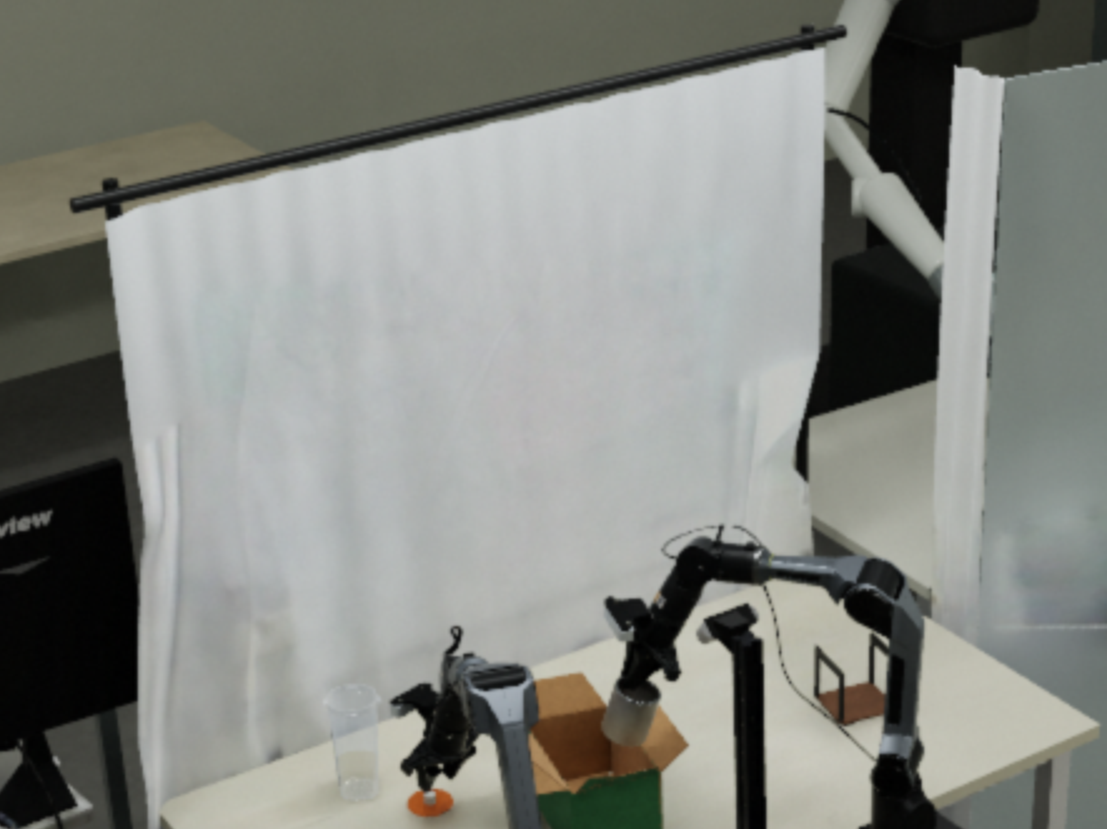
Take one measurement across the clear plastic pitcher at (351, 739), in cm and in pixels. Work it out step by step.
Actual size ≈ 18.0 cm
Edges: (351, 683), (351, 798)
Size in the image = 798 − 683 = 115 px
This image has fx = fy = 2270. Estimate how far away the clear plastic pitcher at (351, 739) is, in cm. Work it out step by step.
Depth = focal length × actual size ÷ size in the image = 2270 × 18.0 ÷ 115 = 355.3 cm
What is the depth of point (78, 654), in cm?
359.9
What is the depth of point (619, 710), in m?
3.325
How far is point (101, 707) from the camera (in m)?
3.656
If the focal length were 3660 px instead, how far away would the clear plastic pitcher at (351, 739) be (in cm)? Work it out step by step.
Depth = focal length × actual size ÷ size in the image = 3660 × 18.0 ÷ 115 = 572.9 cm
